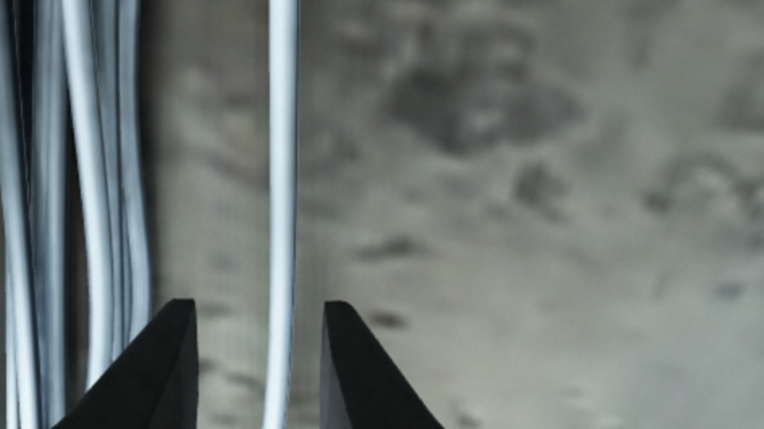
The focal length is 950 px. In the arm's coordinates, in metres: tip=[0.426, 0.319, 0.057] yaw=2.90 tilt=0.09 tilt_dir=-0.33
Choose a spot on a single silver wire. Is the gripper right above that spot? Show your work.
Single silver wire: pixel (283, 292)
Where the gripper would land: (271, 269)
Error right in the image ≈ 0.002 m
Error up in the image ≈ -0.004 m
Image right, in the arm's axes = (cos(yaw), sin(yaw)) = (cos(2.90), sin(2.90)) = (-0.971, 0.239)
Image up, in the arm's axes = (-sin(yaw), cos(yaw)) = (-0.239, -0.971)
Move = error right × image right + error up × image up = 0.002 × (-0.971, 0.239) + (-0.004) × (-0.239, -0.971) = (-0.001, 0.004) m
Target = tip + move = (0.426, 0.319) + (-0.001, 0.004) = (0.425, 0.323) m
Distance to move = √((-0.001)² + 0.004²) = 0.004 m
Lined up (within 0.02 m)? 0.004 < 0.02, so yes
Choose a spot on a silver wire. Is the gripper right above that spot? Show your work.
Silver wire: pixel (102, 249)
Where the gripper would land: (271, 269)
Error right in the image ≈ -0.022 m
Error up in the image ≈ 0.001 m
Image right, in the arm's axes = (cos(yaw), sin(yaw)) = (cos(2.90), sin(2.90)) = (-0.971, 0.239)
Image up, in the arm's axes = (-sin(yaw), cos(yaw)) = (-0.239, -0.971)
Move = error right × image right + error up × image up = -0.022 × (-0.971, 0.239) + 0.001 × (-0.239, -0.971) = (0.021, -0.006) m
Target = tip + move = (0.426, 0.319) + (0.021, -0.006) = (0.447, 0.313) m
Distance to move = √(0.021² + (-0.006)²) = 0.022 m
Lined up (within 0.02 m)? 0.022 ≥ 0.02, so no
